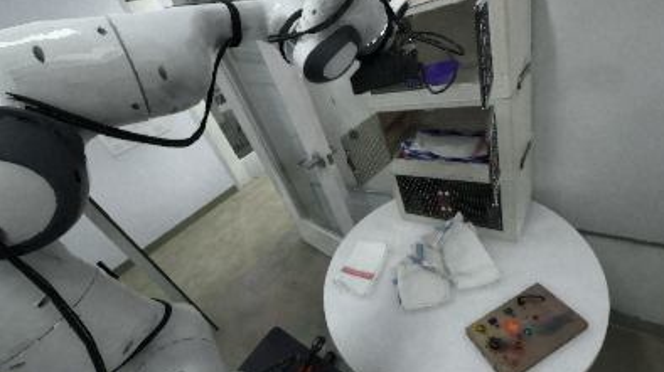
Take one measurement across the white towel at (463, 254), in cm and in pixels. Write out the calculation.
Physical span ≈ 13.4 cm
Opposite edges: (448, 265), (481, 243)
Span in pixels = √((481 - 448)² + (265 - 243)²) = 40 px
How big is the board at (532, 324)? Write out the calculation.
Physical span ≈ 26.5 cm
Opposite edges: (484, 358), (563, 303)
Span in pixels = √((563 - 484)² + (358 - 303)²) = 96 px
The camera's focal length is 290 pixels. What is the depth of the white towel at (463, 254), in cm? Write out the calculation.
Depth = focal length × physical span / span in pixels = 290 × 13.4 / 40 = 97.2 cm
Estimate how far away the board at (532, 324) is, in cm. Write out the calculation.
Depth = focal length × physical span / span in pixels = 290 × 26.5 / 96 = 80.1 cm
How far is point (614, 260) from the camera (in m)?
1.17
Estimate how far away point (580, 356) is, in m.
0.69
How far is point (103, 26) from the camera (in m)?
0.28
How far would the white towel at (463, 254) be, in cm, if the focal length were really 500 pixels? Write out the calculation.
Depth = focal length × physical span / span in pixels = 500 × 13.4 / 40 = 167.5 cm
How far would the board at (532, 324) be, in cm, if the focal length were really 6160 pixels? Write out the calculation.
Depth = focal length × physical span / span in pixels = 6160 × 26.5 / 96 = 1700.4 cm
